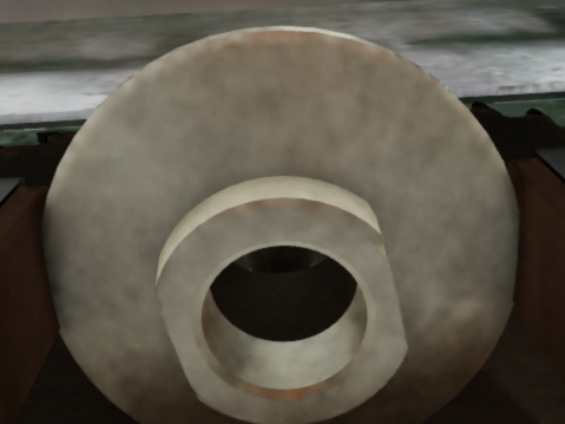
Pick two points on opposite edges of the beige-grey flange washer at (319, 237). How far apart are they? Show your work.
Actual span: about 5.0 cm
Endpoints: (50, 286), (517, 201)
Span in the image = sqrt((517 - 50)^2 + (286 - 201)^2) = 475 px
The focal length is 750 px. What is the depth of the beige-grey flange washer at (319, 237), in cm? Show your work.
Depth = focal length * actual span / span in the image = 750 * 5.0 / 475 = 7.9 cm
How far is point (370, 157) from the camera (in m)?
0.073
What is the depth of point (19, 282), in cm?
7.2
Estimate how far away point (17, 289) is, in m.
0.071
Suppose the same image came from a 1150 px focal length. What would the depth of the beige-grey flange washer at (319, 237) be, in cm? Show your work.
Depth = focal length * actual span / span in the image = 1150 * 5.0 / 475 = 12.1 cm
